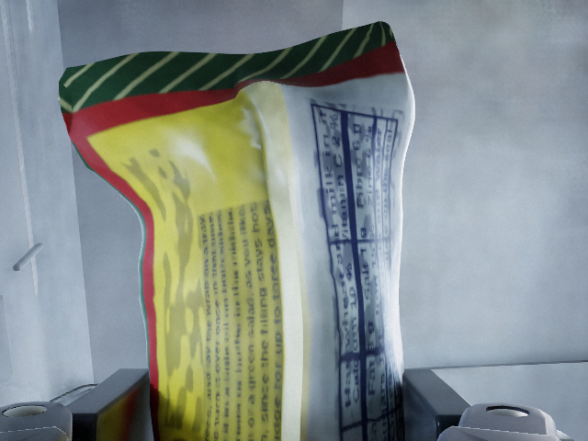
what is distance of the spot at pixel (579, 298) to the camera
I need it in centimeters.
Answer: Roughly 31.8 centimeters.
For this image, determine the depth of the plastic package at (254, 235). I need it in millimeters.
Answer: Roughly 104 millimeters.
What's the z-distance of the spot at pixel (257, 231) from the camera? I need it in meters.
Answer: Roughly 0.104 meters.
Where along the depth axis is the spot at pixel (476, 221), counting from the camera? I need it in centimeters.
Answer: Roughly 29.6 centimeters.
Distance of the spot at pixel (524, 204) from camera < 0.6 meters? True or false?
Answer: True.
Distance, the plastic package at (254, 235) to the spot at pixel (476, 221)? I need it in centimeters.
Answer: Roughly 21.4 centimeters.
